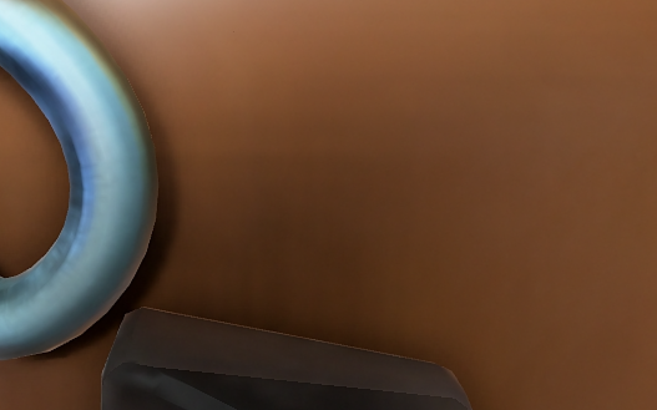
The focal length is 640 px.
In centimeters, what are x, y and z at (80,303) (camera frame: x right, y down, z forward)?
(-2.4, 1.0, 6.1)

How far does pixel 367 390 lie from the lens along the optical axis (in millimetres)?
64

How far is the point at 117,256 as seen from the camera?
61 mm

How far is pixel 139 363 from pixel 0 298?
16 millimetres

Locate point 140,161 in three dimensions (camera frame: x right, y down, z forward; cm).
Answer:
(-1.8, -0.4, 6.0)

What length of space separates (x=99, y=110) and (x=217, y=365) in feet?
0.09

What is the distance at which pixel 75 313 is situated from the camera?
6.1cm

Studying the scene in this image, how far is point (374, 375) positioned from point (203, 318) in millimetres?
20

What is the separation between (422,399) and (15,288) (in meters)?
0.04

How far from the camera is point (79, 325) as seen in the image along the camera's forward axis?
6.2 cm

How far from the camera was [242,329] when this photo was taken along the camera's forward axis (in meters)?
0.07

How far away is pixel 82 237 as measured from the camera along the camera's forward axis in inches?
2.34

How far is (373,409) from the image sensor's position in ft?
0.20

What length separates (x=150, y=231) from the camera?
0.06 m

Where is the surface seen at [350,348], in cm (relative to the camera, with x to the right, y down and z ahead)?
(0.2, 1.6, 7.1)

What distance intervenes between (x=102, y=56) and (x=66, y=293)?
2.3 cm

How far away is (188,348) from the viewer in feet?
0.20
